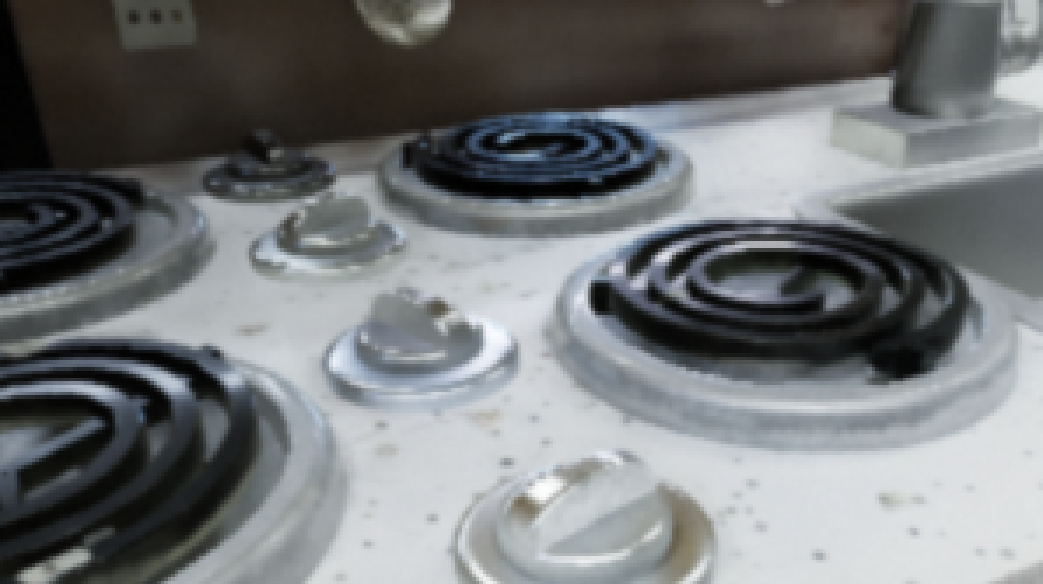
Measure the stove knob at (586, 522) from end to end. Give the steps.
Actual span ≈ 3.5 cm
Endpoints: (504, 550), (664, 497)
Apparent span = √((664 - 504)² + (550 - 497)²) = 169 px
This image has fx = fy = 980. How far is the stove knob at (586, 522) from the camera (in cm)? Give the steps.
Depth = focal length × actual span / apparent span = 980 × 3.5 / 169 = 20.3 cm
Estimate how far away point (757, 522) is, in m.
0.211
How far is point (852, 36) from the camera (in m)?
0.589
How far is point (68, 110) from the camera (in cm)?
41.3
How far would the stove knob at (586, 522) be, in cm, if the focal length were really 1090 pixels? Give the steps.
Depth = focal length × actual span / apparent span = 1090 × 3.5 / 169 = 22.6 cm
